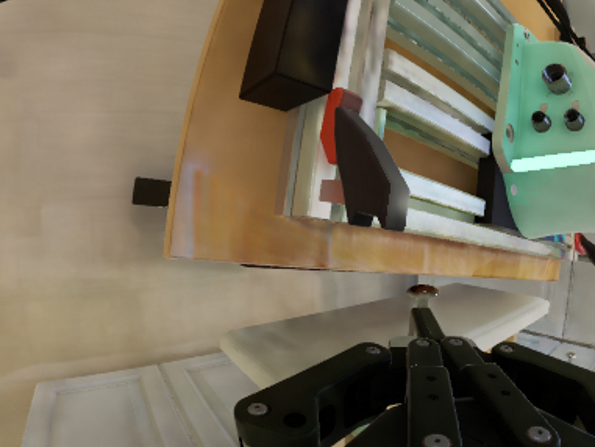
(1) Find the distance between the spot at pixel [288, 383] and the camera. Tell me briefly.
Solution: 3.7 in.
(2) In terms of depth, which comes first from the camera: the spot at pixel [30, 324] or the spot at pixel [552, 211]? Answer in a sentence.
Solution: Pretty sure it's the spot at pixel [552, 211].
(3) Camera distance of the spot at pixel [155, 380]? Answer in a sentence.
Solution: That's 28.6 in.
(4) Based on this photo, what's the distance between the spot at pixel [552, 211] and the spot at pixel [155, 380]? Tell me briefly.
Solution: Roughly 32.5 in.
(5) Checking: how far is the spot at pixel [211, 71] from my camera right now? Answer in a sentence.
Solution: I'd say 7.1 in.
